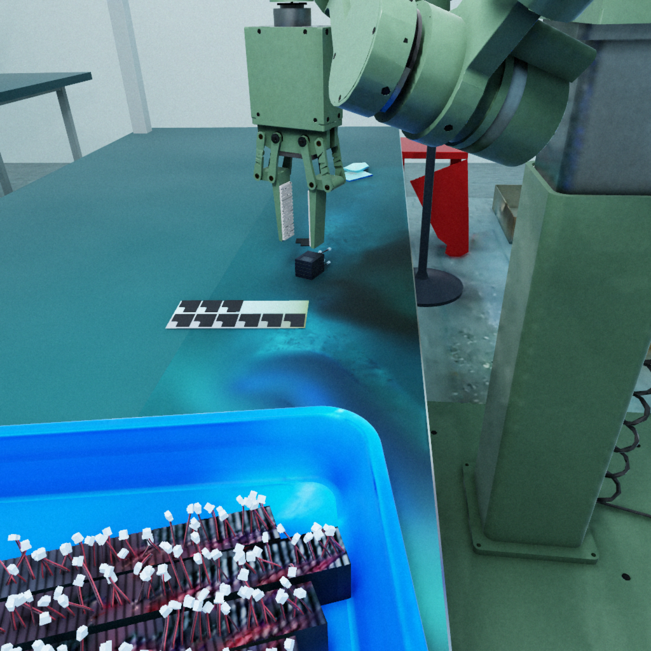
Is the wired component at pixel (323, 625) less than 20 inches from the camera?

yes

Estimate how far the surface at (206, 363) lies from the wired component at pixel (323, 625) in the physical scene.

11.7 inches

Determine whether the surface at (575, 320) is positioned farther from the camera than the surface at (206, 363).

yes

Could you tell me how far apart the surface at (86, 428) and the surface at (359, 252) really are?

18.0 inches

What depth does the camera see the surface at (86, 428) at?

14.5 inches

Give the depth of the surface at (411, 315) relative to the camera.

22.9 inches

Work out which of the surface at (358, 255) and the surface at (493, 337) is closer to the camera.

the surface at (358, 255)

